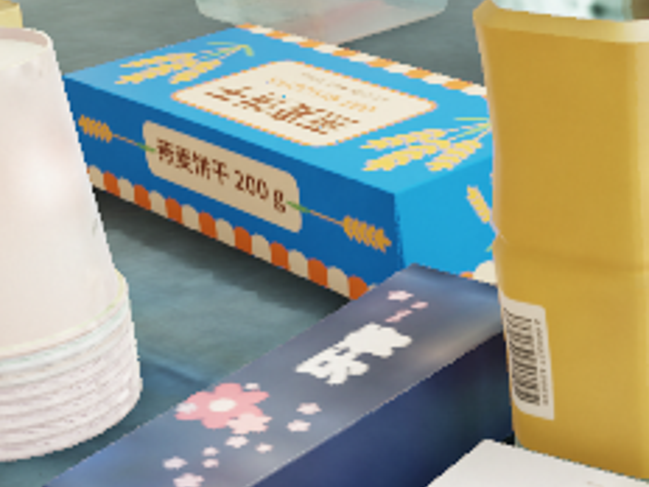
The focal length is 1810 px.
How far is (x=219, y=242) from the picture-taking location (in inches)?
27.72

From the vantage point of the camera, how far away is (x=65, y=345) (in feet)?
1.813

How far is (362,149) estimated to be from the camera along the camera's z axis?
64.7 cm

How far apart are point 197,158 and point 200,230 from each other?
32mm

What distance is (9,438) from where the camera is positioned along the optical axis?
55.4 cm

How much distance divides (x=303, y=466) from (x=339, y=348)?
6.1 cm

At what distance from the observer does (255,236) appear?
68.1 centimetres

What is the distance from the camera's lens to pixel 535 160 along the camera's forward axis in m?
0.469

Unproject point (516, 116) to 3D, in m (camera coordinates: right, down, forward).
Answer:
(0.050, -0.033, 0.467)

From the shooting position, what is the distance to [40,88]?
0.535 meters

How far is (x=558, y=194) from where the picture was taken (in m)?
0.468

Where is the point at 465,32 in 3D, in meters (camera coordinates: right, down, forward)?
(0.074, -0.110, 0.941)

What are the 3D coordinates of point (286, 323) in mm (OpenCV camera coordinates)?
(-13, 28, 631)

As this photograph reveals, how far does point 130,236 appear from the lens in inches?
28.23
